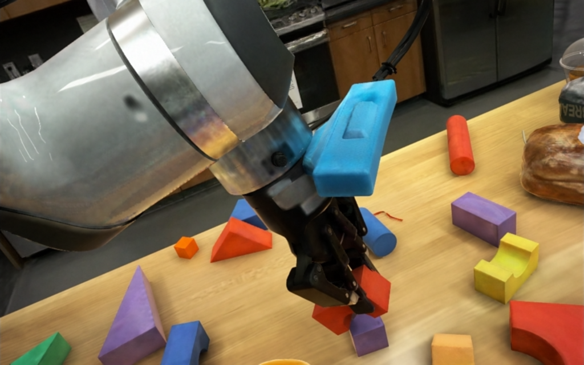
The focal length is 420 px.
How big is the yellow block at column 520, row 250 along its longest side in cm? Answer in a sentence. -> That's around 8.4 centimetres.
